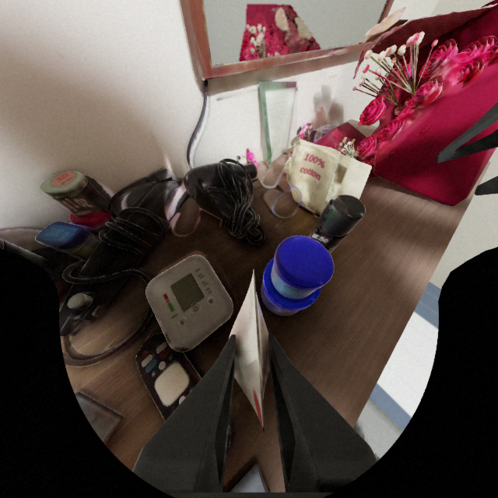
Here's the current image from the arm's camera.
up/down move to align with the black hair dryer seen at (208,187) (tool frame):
13 cm up
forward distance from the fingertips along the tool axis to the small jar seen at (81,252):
13 cm
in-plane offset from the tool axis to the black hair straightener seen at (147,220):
19 cm to the left; 7 cm up
